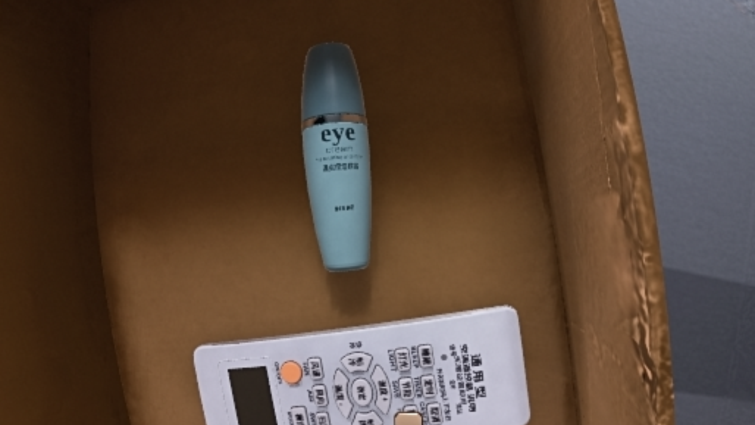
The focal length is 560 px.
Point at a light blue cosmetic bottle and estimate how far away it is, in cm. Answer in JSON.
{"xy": [344, 200], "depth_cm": 20.4}
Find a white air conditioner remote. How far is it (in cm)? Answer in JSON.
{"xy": [282, 413], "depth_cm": 21.1}
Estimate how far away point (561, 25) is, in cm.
15.7
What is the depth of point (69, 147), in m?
0.214
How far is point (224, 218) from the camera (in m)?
0.229
